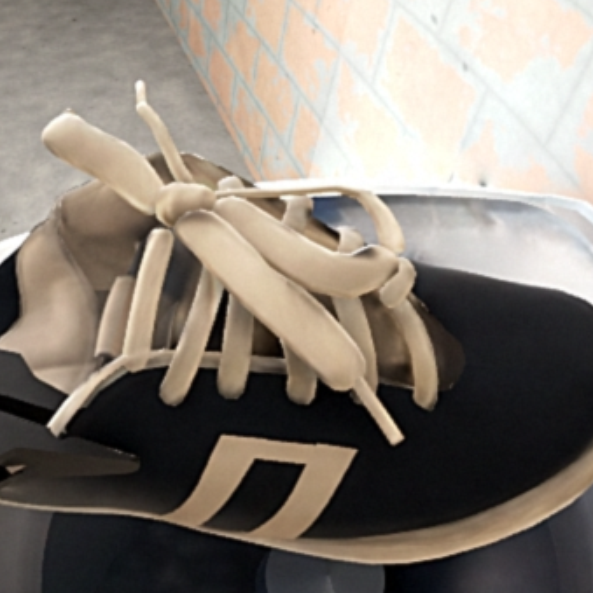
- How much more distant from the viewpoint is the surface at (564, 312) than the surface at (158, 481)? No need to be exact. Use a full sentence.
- Along the optical axis, the surface at (564, 312) is offset behind the surface at (158, 481) by 5 cm.
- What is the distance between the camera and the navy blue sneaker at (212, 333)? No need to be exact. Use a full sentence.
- Seen from the camera, the navy blue sneaker at (212, 333) lies at a depth of 16 cm.
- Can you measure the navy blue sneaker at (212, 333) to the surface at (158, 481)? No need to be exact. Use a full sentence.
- Measured in 3D, the distance from the navy blue sneaker at (212, 333) to the surface at (158, 481) is 4 cm.
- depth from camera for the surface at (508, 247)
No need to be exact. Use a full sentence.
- The surface at (508, 247) sits 45 cm from the camera.
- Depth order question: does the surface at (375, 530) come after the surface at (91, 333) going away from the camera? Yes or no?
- no
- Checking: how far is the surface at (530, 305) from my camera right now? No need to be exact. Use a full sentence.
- The surface at (530, 305) sits 19 cm from the camera.
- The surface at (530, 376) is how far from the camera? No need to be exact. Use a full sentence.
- In this image, the depth of the surface at (530, 376) is roughly 17 cm.
